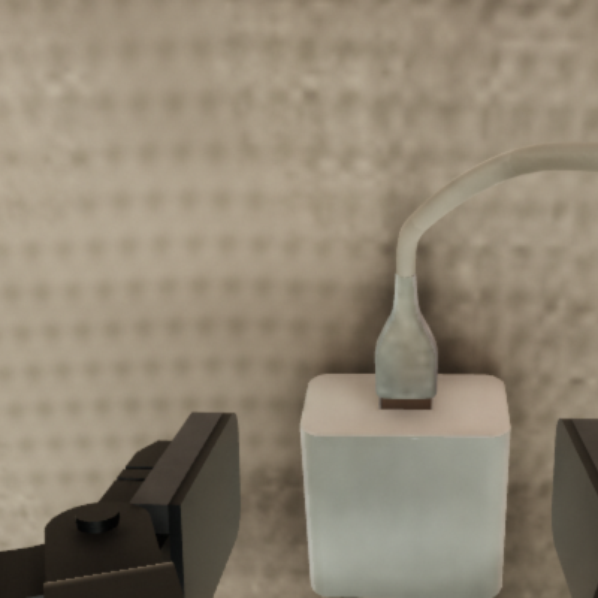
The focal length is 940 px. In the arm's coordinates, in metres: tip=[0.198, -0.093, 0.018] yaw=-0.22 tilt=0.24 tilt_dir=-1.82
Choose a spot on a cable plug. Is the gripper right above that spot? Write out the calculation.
Cable plug: at (398, 381)
Where the gripper would land: (403, 293)
Error right in the image ≈ 0.000 m
Error up in the image ≈ -0.023 m
Image right, in the arm's axes = (cos(yaw), sin(yaw)) = (cos(-0.22), sin(-0.22)) = (0.976, -0.218)
Image up, in the arm's axes = (-sin(yaw), cos(yaw)) = (0.218, 0.976)
Move = error right · image right + error up · image up = 0.000 · (0.976, -0.218) + (-0.023) · (0.218, 0.976) = (-0.005, -0.022) m
New position = tip + move = (0.198, -0.093) + (-0.005, -0.022) = (0.193, -0.115) m
Length of the move = √((-0.005)² + (-0.022)²) = 0.023 m
Lined up (within 0.02 m)? 0.023 ≥ 0.02, so no
